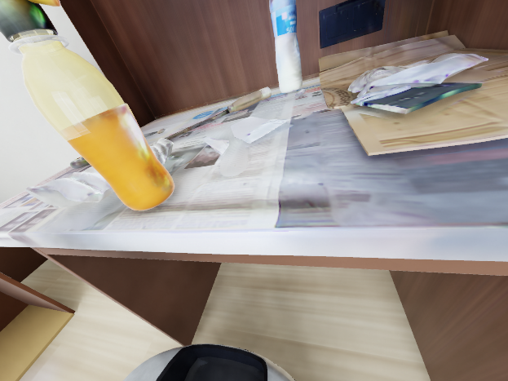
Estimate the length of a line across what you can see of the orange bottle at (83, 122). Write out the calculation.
Real span ≈ 5.7 cm
Endpoints: (65, 140), (117, 91)
Span in the image = √((117 - 65)² + (140 - 91)²) = 71 px
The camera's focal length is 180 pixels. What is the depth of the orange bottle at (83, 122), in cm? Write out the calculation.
Depth = focal length × real span / span in the image = 180 × 5.7 / 71 = 14.5 cm
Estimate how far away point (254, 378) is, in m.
0.507
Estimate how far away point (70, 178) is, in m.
0.218
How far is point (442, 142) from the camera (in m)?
0.148
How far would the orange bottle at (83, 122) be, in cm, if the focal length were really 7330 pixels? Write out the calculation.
Depth = focal length × real span / span in the image = 7330 × 5.7 / 71 = 588.5 cm
